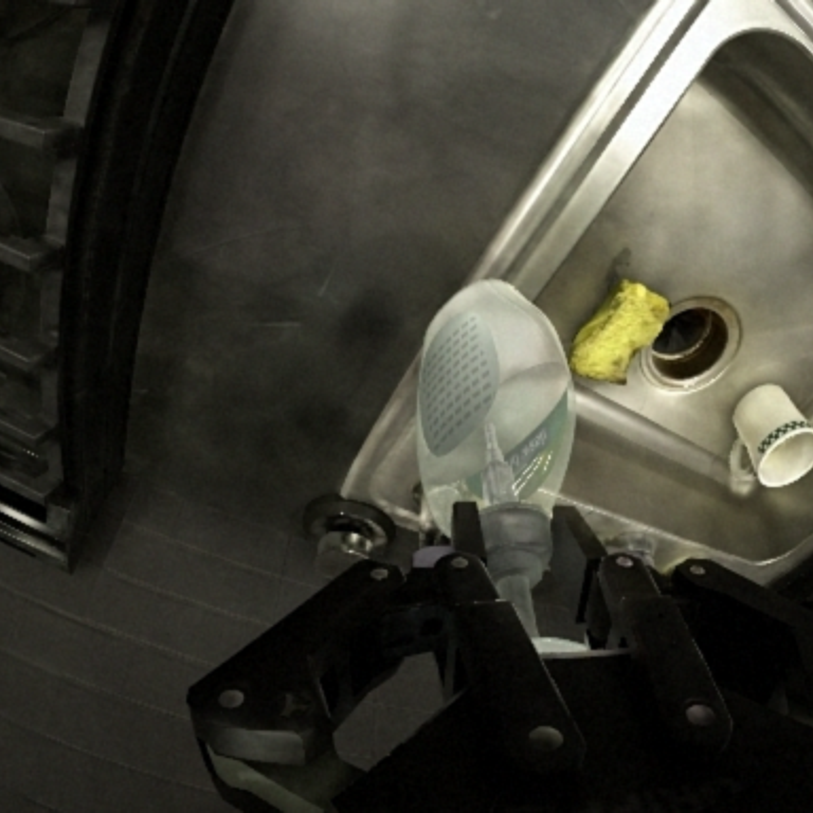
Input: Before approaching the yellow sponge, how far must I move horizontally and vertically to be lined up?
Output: Right: 138 mm, up: 32 mm
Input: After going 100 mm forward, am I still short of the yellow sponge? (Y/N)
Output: Y
